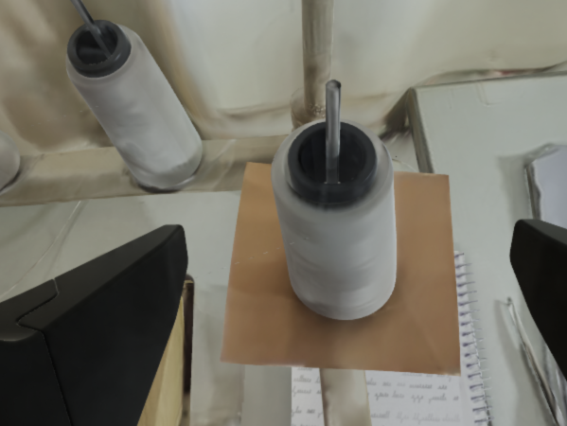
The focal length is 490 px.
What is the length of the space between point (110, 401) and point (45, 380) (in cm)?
1.8

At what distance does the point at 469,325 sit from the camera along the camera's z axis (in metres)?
0.38

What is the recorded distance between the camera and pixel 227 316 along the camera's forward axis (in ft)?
0.85

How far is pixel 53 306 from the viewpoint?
0.07 m

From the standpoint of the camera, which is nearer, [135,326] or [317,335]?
[135,326]

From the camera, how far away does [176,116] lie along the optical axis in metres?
0.28

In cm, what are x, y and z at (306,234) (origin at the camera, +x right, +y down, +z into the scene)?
(0.8, 0.8, 17.3)

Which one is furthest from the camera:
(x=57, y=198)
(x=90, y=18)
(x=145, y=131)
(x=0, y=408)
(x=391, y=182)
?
(x=57, y=198)

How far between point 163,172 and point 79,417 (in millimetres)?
252

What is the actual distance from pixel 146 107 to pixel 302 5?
96 millimetres

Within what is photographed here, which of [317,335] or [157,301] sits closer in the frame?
[157,301]

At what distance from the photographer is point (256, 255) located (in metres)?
0.27

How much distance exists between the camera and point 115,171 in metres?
0.34

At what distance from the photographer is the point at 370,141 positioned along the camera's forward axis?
16.1 centimetres

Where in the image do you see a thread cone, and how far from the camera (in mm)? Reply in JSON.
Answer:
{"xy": [344, 212], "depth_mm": 158}

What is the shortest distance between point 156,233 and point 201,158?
0.24 metres

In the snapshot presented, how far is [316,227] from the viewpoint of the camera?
0.17 m

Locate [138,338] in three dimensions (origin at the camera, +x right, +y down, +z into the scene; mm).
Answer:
(-26, 22, 86)
